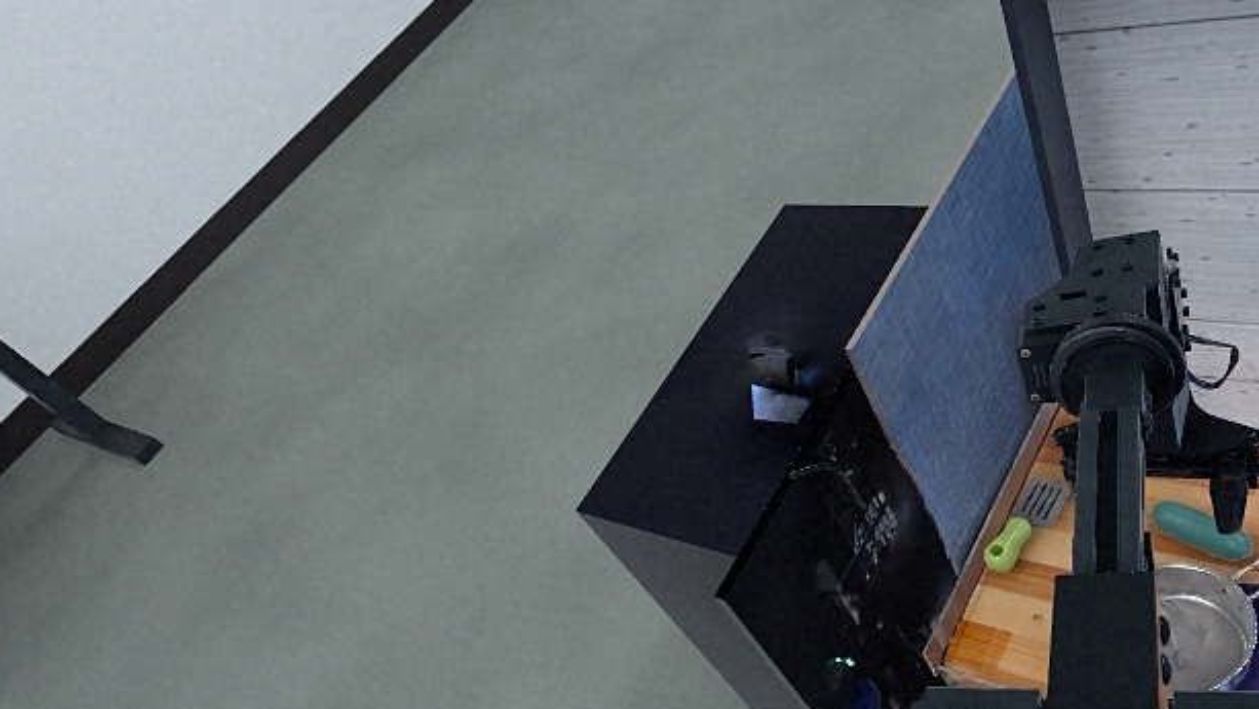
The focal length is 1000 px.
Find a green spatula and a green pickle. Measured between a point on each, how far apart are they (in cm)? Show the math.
Green spatula: pixel (1011, 541), depth ≈ 74.0 cm
Green pickle: pixel (1190, 518), depth ≈ 68.7 cm
Difference in the image plane ≈ 11.0 cm
Depth difference = 74.0 − 68.7 = 5.3 cm
Total distance = √(difference in the image plane² + depth difference²) = √(11.0² + 5.3²) = 12.2 cm
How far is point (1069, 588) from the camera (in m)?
0.293
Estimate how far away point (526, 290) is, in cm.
233.0
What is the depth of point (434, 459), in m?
2.059
